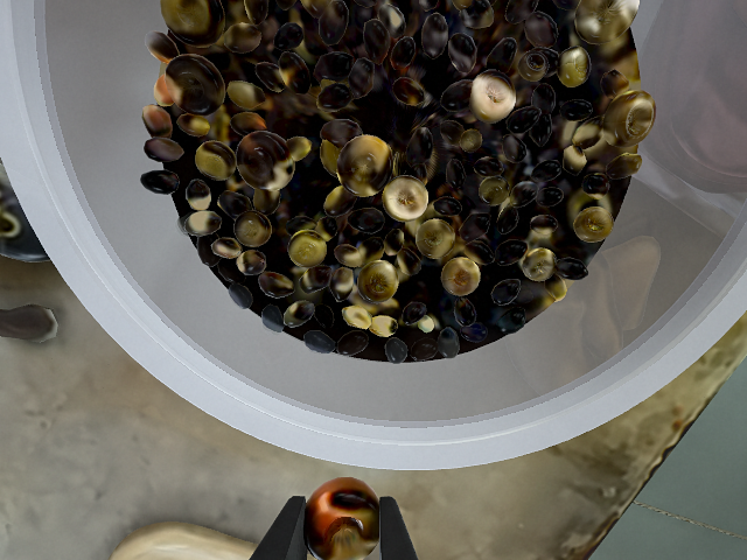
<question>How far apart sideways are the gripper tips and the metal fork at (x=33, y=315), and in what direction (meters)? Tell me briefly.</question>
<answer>Close to 0.160 m to the left.</answer>
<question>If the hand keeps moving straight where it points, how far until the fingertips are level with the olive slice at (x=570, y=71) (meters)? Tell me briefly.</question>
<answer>0.075 m.</answer>
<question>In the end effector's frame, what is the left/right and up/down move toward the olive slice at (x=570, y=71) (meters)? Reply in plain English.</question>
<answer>Needs 0.068 m to the right and 0.096 m up to point at the olive slice at (x=570, y=71).</answer>
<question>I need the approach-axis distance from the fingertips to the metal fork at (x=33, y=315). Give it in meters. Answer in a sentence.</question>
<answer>The metal fork at (x=33, y=315) is 0.108 m ahead.</answer>
